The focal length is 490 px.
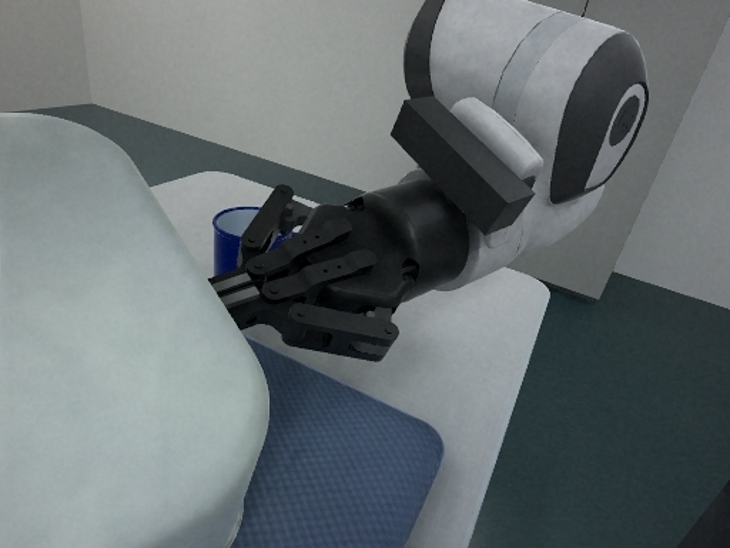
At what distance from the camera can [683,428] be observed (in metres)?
1.582

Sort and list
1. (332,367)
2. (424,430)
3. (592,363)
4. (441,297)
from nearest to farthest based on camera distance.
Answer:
(424,430)
(332,367)
(441,297)
(592,363)

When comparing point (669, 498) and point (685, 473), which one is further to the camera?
point (685, 473)

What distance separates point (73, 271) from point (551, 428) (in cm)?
155.6

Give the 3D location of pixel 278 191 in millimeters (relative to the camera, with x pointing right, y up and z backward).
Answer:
(-53, 51, -300)

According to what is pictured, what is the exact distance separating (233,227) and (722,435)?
1790mm

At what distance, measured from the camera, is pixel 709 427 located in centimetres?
160.7

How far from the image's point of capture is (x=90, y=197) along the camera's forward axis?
0.624ft

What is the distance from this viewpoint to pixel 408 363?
0.452 metres

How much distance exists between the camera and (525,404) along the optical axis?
156.7 cm

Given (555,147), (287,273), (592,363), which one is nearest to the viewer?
(287,273)

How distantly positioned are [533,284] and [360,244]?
0.404 meters

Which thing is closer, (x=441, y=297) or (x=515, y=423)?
(x=441, y=297)

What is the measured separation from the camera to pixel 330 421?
0.347m

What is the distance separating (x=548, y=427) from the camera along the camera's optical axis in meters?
1.493

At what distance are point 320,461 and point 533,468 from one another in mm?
1214

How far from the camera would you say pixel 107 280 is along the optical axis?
0.171 metres

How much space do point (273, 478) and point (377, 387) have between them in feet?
0.454

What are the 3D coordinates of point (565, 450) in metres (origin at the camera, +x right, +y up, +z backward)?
(0.586, -0.515, -1.422)

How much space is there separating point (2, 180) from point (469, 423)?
1.138ft

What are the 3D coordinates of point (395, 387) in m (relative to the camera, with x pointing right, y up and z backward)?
(0.027, -0.098, -0.421)

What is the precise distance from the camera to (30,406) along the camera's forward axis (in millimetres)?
138

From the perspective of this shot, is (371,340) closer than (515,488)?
Yes
